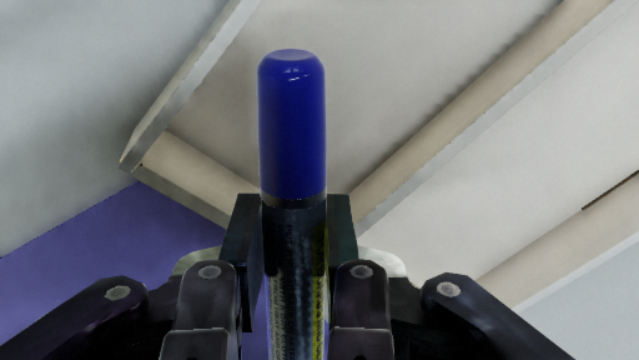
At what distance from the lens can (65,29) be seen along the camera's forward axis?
0.662 feet

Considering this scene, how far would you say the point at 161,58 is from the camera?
20.9 cm

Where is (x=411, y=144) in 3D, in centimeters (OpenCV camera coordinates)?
(3.6, -1.4, 22.2)

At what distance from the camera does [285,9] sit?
194 mm

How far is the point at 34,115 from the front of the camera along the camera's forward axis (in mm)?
224

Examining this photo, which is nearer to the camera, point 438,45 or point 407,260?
point 438,45

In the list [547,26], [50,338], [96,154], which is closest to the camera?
[50,338]

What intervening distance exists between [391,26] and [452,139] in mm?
45

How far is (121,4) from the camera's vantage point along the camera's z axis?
0.20 meters

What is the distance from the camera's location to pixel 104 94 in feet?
0.71

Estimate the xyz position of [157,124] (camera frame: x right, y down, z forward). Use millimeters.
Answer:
(-55, -19, 191)

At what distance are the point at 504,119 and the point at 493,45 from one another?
0.03 meters

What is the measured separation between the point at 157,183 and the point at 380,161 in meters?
0.09

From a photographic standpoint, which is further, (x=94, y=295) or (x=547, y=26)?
(x=547, y=26)

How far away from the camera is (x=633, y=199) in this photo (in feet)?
0.76

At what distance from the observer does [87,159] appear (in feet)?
0.78

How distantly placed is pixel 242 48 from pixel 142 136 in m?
0.05

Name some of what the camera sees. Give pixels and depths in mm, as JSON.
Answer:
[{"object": "marker", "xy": [286, 326], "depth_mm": 166}]
